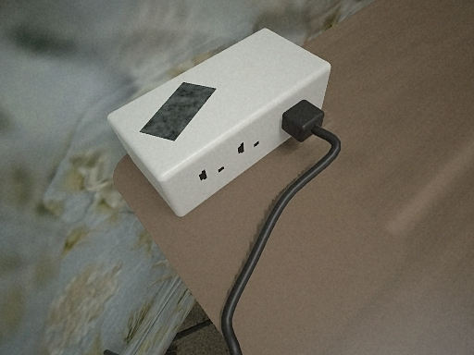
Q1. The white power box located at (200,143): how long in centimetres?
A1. 13.8 cm.

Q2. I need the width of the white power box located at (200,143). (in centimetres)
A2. 7.8 cm.

